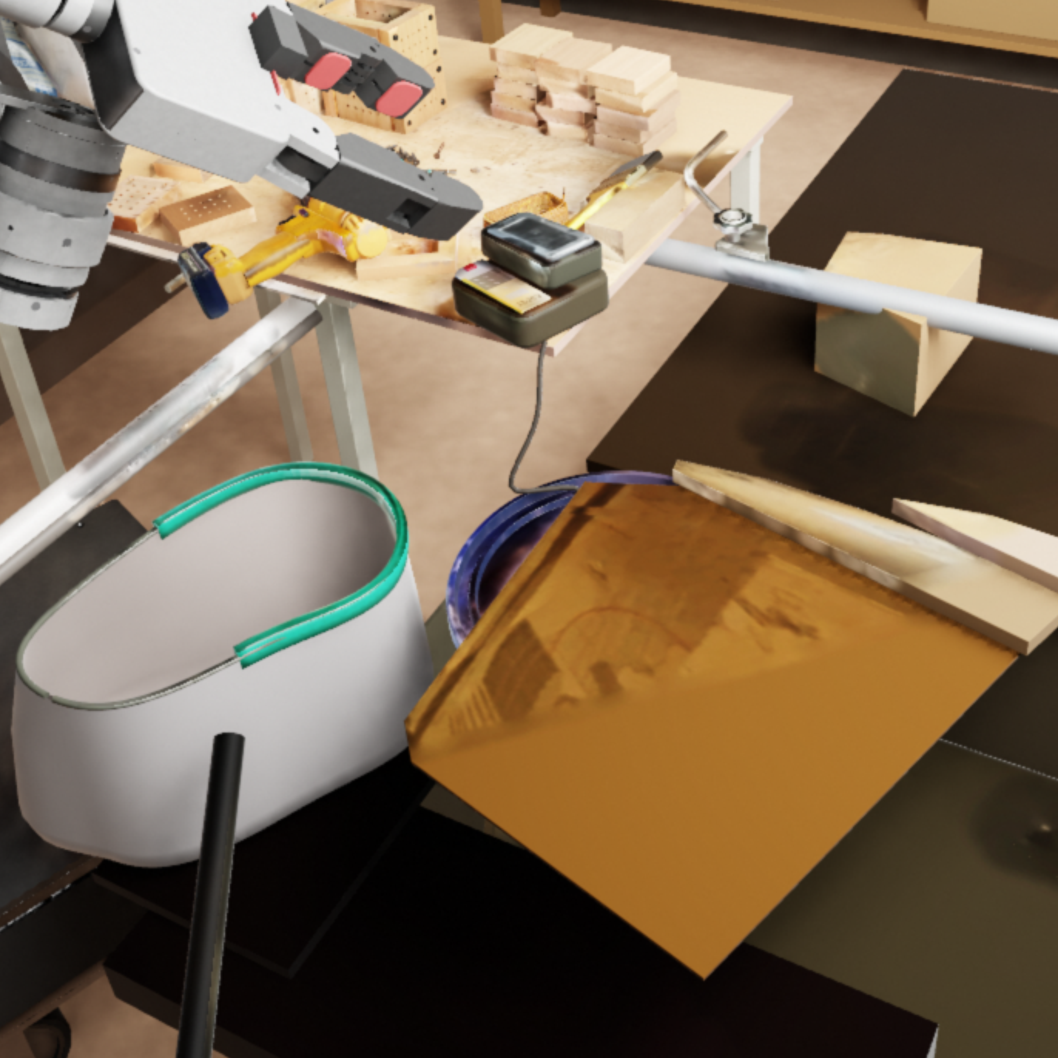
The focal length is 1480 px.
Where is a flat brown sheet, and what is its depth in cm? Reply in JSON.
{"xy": [625, 653], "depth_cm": 123.6}
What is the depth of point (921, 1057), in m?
1.191
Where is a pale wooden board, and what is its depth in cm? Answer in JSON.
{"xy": [1021, 605], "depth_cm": 123.4}
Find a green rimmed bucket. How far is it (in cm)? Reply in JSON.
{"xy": [119, 727], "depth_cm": 123.6}
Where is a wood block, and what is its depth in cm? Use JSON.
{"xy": [879, 361], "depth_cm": 155.4}
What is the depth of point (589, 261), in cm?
145.0
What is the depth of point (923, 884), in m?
1.378
